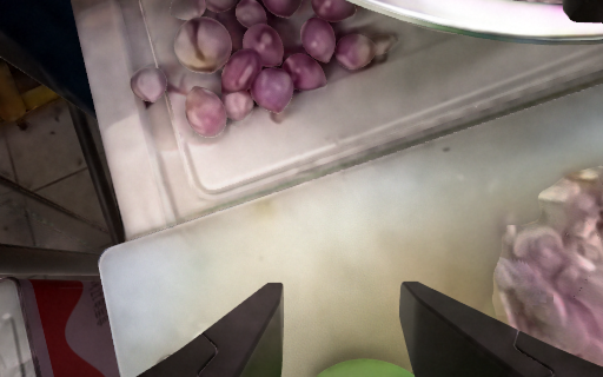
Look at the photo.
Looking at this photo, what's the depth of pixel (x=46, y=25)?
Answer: roughly 54.9 cm
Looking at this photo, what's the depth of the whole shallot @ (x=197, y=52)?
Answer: roughly 24.8 cm
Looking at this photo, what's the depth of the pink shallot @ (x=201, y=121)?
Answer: roughly 24.4 cm
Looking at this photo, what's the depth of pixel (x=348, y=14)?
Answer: roughly 26.4 cm
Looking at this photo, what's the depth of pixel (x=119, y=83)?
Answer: roughly 27.7 cm
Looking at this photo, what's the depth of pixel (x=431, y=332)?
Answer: roughly 8.5 cm
